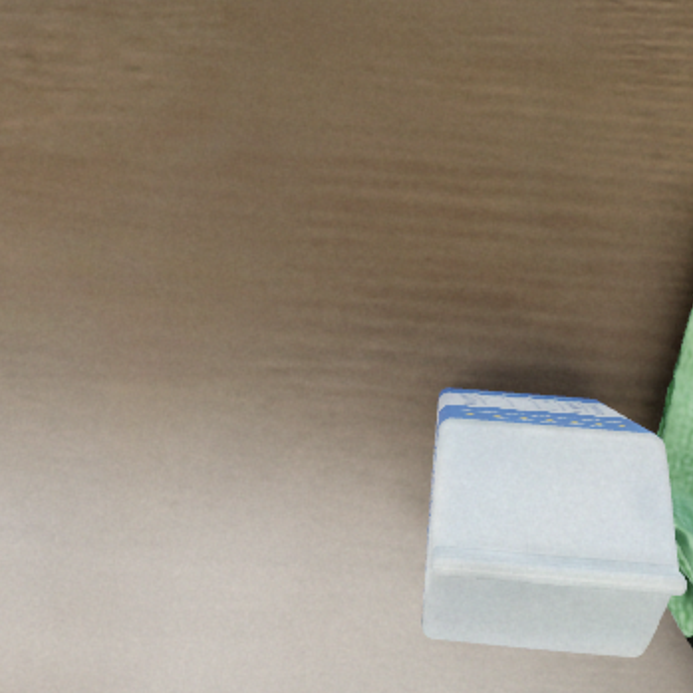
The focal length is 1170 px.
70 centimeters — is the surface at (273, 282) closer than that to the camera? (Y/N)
Y.

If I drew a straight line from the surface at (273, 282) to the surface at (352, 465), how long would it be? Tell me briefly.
Looks like 4.7 centimeters.

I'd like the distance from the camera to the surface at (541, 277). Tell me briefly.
Somewhere near 27.3 centimeters.

